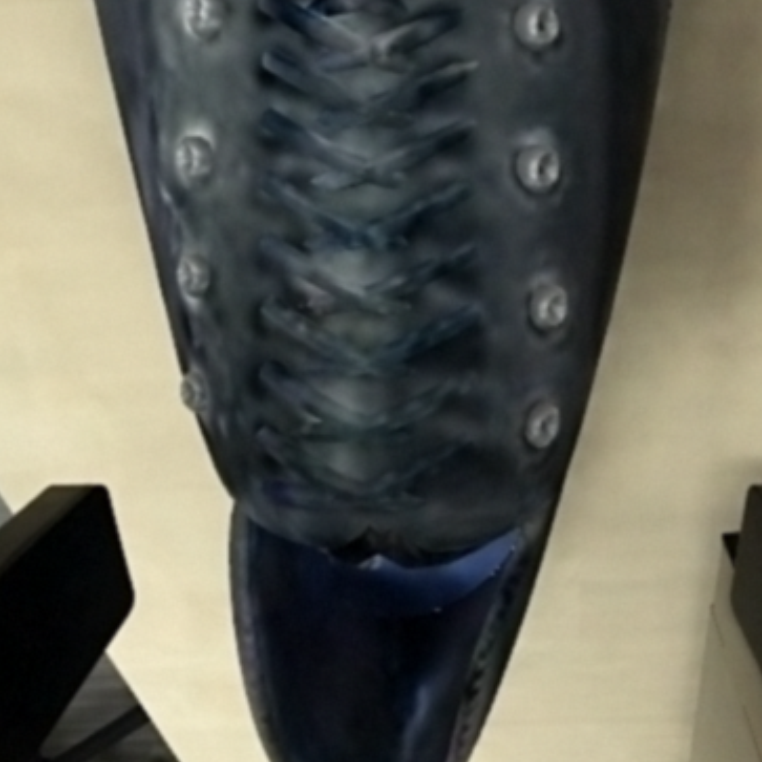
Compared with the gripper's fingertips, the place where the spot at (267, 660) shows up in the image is lower.
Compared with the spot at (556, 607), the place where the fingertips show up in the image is higher.
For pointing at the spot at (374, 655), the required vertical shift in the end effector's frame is down.
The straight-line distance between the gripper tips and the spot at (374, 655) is 9.9 cm.
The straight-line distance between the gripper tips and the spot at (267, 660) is 5.9 cm.
